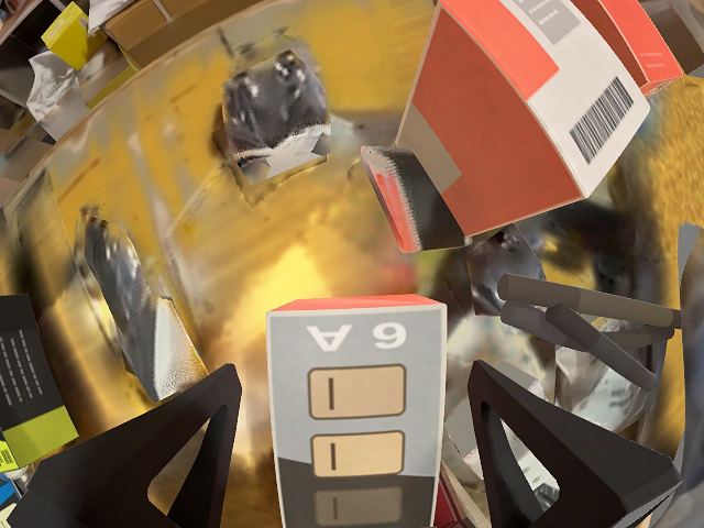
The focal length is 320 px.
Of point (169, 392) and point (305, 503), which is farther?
point (169, 392)

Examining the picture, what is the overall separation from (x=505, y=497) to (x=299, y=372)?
0.075m

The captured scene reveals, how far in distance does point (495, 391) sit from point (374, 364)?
0.037 metres

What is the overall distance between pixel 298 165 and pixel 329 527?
5.80 inches

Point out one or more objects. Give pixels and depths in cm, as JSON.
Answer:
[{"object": "upright orange box", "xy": [517, 123], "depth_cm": 6.0}]

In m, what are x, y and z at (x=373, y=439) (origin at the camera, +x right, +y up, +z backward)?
(0.007, -0.054, -0.090)

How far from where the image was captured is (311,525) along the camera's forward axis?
8.8 centimetres

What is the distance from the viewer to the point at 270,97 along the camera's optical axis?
0.370ft

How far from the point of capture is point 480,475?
4.10 inches

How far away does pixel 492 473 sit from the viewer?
80 mm

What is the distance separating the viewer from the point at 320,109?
0.418 feet

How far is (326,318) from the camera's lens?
0.091m

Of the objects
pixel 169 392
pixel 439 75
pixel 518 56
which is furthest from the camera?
pixel 169 392

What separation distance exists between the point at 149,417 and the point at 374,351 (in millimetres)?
64

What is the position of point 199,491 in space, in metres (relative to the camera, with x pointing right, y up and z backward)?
(-0.048, -0.071, -0.076)

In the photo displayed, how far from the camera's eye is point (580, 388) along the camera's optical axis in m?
0.125

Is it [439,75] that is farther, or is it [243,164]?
[243,164]

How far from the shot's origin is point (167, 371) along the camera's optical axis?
0.118 metres
